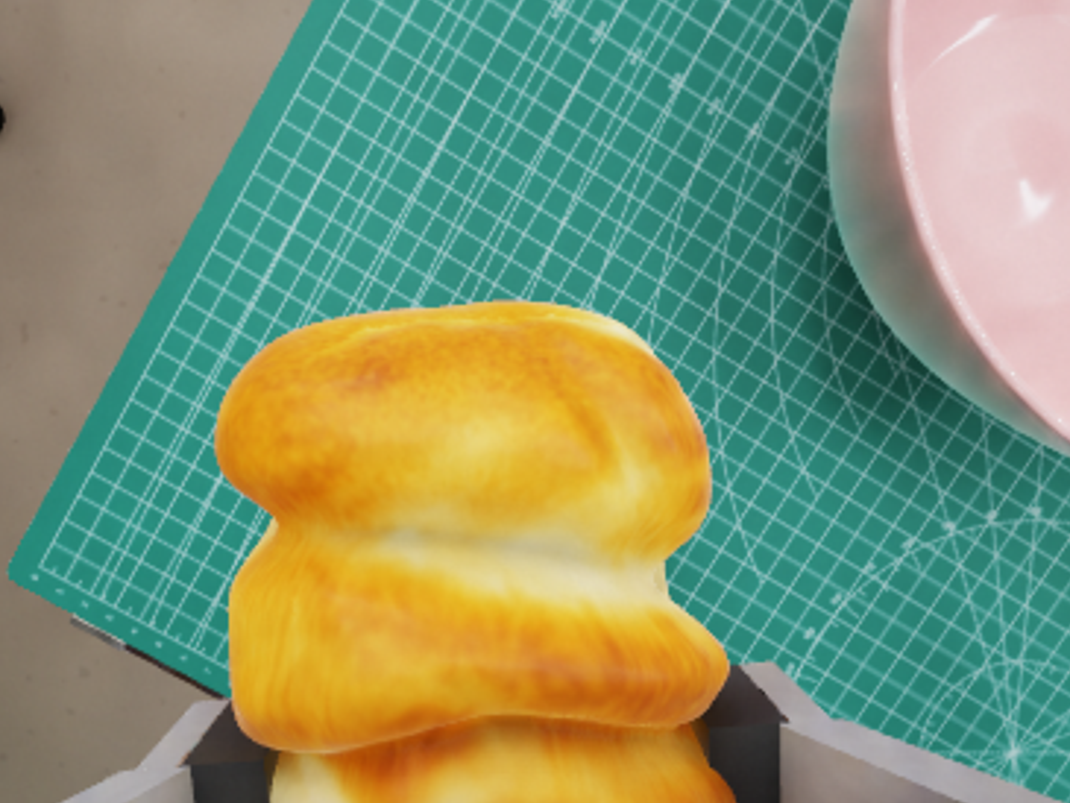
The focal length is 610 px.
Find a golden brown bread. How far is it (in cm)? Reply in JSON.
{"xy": [403, 458], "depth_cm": 6.0}
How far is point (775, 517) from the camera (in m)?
0.224
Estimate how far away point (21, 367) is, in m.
0.973
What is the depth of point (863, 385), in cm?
22.0
